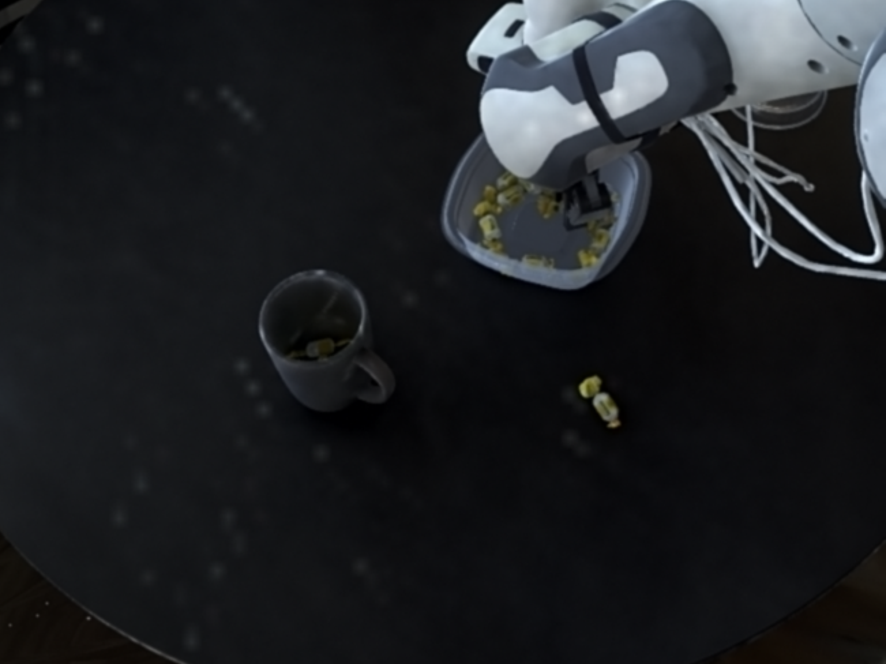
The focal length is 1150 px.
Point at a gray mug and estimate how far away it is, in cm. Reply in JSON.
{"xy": [310, 315], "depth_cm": 100.3}
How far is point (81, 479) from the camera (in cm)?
100.2
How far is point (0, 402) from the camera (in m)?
1.055
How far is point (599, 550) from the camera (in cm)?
90.9
